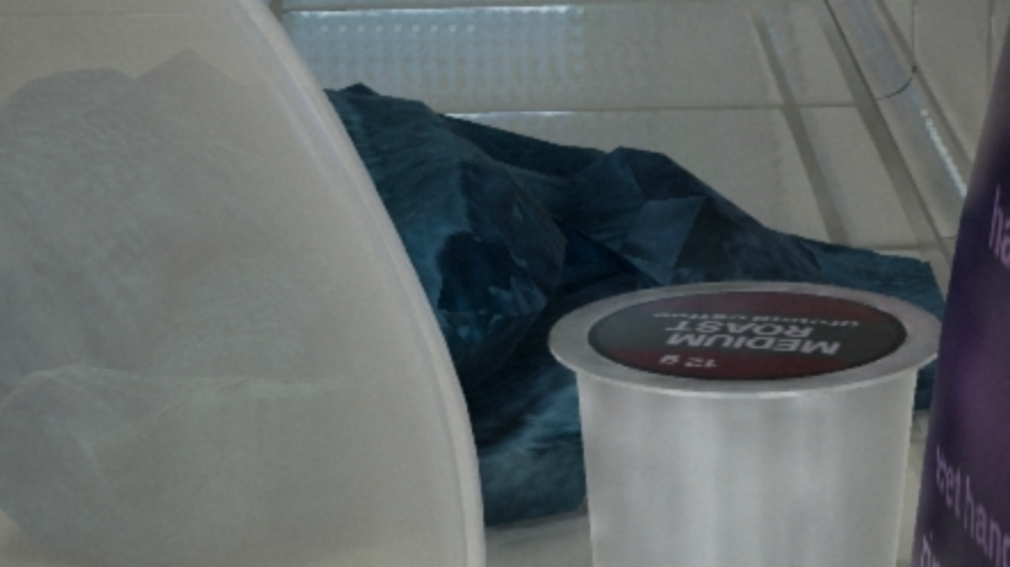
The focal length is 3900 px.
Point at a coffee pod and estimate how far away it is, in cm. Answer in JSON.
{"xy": [799, 417], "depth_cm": 46.8}
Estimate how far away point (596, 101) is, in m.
0.815
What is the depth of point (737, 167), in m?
0.759
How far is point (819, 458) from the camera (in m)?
0.471
